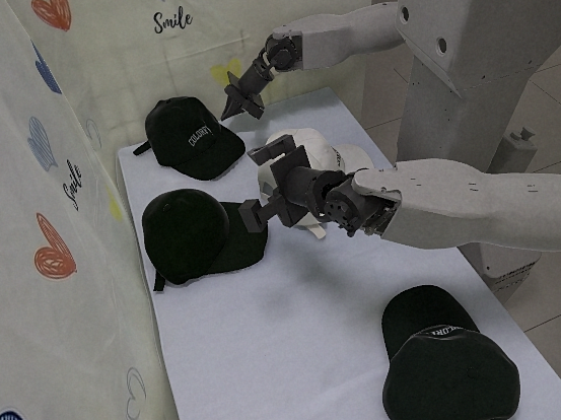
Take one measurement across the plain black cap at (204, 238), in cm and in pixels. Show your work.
True size: about 17.4 cm
Edges: (191, 188), (214, 273)
Apparent size = sqrt((214 - 191)^2 + (273 - 188)^2) = 88 px
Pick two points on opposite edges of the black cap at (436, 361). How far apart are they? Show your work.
True size: about 17.8 cm
Edges: (389, 362), (512, 360)
Apparent size = sqrt((512 - 389)^2 + (362 - 360)^2) = 123 px
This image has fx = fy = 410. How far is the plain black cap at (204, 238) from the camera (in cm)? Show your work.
Depth = focal length * true size / apparent size = 410 * 17.4 / 88 = 81.1 cm
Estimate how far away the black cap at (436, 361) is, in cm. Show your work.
Depth = focal length * true size / apparent size = 410 * 17.8 / 123 = 59.3 cm
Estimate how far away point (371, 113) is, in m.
2.211
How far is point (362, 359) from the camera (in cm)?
71.2
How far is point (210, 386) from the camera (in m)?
0.702
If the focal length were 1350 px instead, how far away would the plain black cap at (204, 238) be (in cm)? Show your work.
Depth = focal length * true size / apparent size = 1350 * 17.4 / 88 = 266.9 cm
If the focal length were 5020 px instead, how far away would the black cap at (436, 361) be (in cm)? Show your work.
Depth = focal length * true size / apparent size = 5020 * 17.8 / 123 = 726.5 cm
